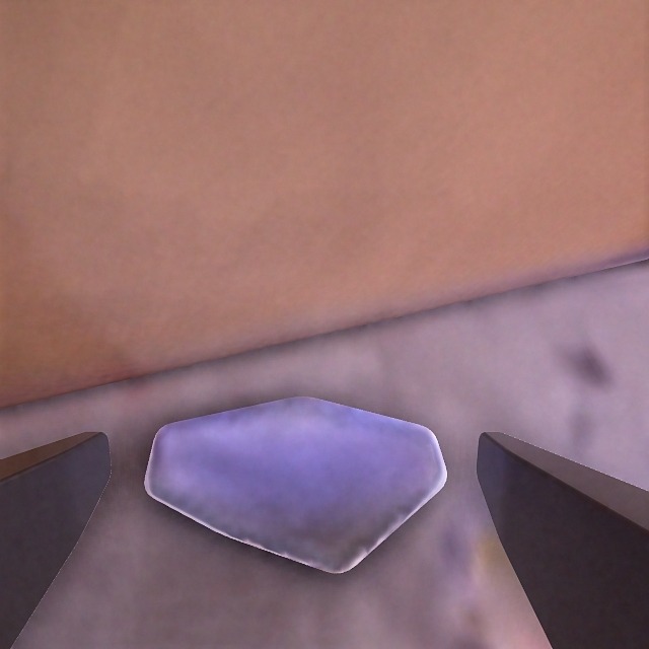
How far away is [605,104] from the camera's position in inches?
3.04

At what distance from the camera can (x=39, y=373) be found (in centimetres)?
10.2

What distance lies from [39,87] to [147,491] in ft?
0.264

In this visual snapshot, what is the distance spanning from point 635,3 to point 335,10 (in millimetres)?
44

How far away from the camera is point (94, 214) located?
0.069m

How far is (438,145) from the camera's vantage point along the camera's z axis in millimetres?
75

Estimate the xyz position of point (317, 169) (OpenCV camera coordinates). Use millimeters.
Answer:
(-1, -26, 73)

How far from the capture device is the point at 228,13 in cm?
5.1

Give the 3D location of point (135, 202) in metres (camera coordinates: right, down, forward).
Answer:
(-0.030, -0.019, 0.069)

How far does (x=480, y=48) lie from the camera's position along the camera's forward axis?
0.062 meters

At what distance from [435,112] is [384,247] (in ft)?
0.104

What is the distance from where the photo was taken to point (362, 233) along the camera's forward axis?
0.295ft

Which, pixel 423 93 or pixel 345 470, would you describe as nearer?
pixel 423 93

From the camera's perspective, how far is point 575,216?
105 millimetres

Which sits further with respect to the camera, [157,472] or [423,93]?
[157,472]

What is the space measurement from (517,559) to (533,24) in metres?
0.084

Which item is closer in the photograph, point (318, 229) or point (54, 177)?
point (54, 177)
